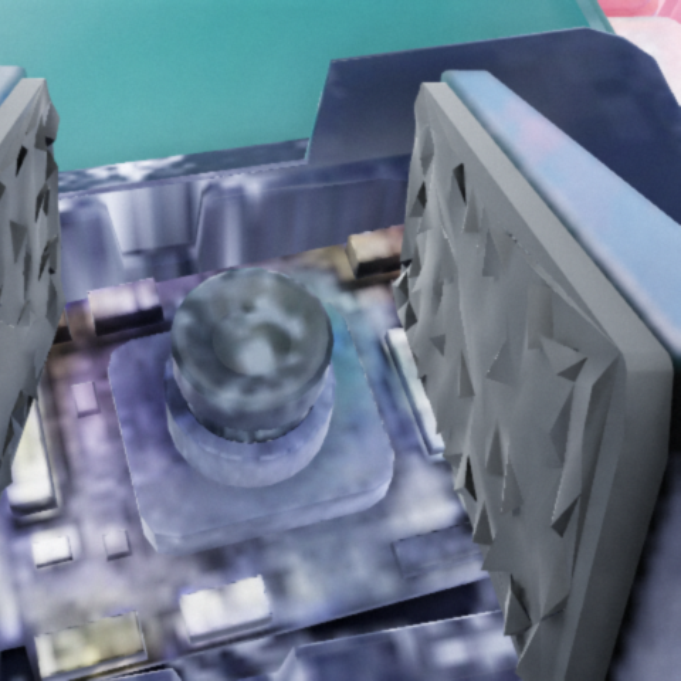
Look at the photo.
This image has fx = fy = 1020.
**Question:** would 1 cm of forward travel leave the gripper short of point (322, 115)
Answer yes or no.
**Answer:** yes

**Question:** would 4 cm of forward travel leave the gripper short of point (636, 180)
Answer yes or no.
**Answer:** no

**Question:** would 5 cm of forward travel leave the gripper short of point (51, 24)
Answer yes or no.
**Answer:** yes

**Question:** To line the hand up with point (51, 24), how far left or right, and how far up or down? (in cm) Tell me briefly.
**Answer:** Needs 2.7 cm to the left and 0.3 cm up to point at point (51, 24).

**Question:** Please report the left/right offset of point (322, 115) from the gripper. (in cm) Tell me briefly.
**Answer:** From here, 1.0 cm to the right.

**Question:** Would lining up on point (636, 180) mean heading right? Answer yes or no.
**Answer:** yes

